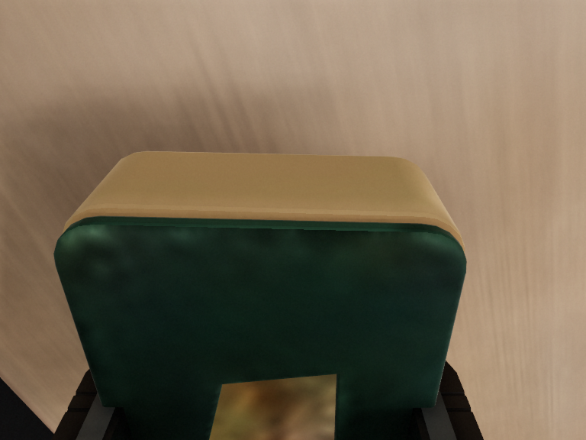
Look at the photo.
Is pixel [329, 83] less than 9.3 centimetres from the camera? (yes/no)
No.
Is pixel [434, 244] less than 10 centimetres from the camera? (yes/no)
Yes.
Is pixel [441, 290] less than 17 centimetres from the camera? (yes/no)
Yes.
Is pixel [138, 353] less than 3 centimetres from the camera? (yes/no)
No.
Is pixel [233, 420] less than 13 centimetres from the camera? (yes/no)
Yes.
